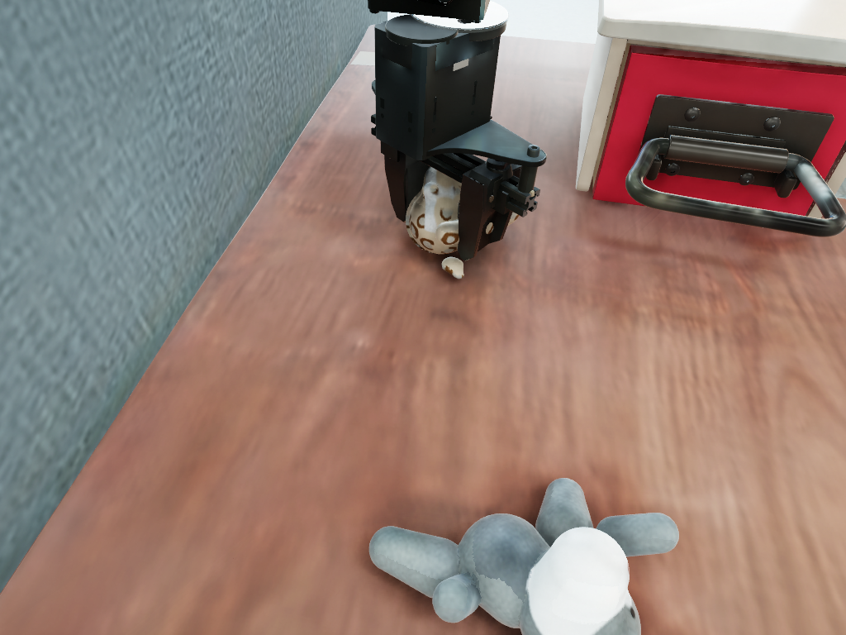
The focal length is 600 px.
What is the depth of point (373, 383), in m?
0.253
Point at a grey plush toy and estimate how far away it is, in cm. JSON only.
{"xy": [556, 560], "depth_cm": 16.1}
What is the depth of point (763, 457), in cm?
23.3
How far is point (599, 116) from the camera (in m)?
0.326
